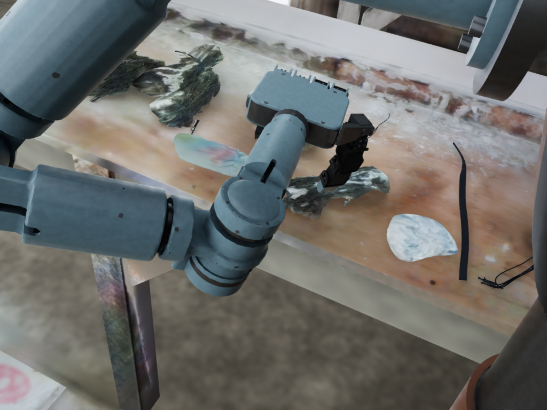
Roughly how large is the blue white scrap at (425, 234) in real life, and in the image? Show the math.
Physical size: about 8.9 cm
Edge pixels: (387, 241), (447, 231)
Size in pixels = sqrt((447 - 387)^2 + (241 - 231)^2) = 61 px
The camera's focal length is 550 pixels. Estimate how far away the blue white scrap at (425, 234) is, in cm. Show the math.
Distance from the camera = focal length * physical size / size in pixels = 550 * 8.9 / 61 = 80.2 cm
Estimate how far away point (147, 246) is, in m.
0.459
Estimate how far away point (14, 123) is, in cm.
42.4
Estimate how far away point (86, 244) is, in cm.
44.4
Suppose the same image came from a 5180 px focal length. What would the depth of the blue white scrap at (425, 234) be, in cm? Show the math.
Distance from the camera = focal length * physical size / size in pixels = 5180 * 8.9 / 61 = 755.8 cm
